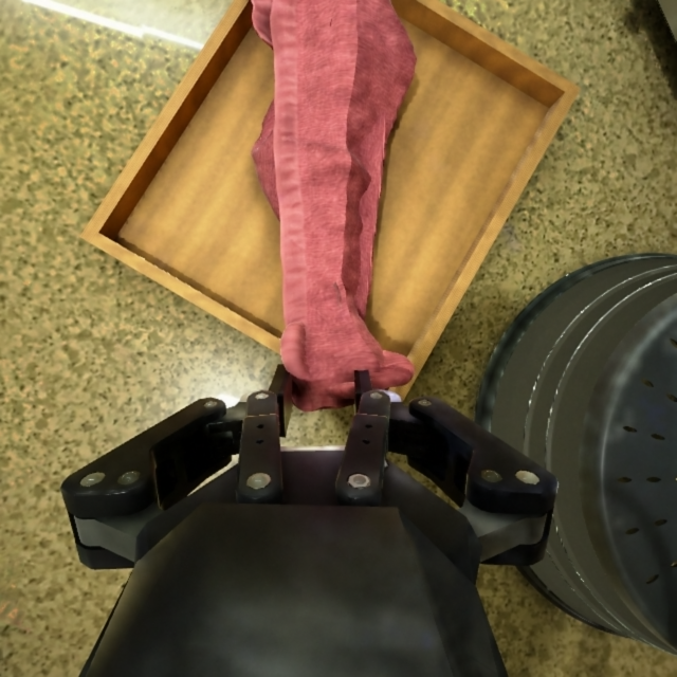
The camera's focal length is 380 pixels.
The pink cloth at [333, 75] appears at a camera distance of 20.9 cm.
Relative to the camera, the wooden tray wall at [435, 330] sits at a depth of 24.0 cm.
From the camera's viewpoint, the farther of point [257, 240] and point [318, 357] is point [257, 240].
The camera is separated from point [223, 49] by 24.6 cm.
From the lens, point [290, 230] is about 21.4 cm away.
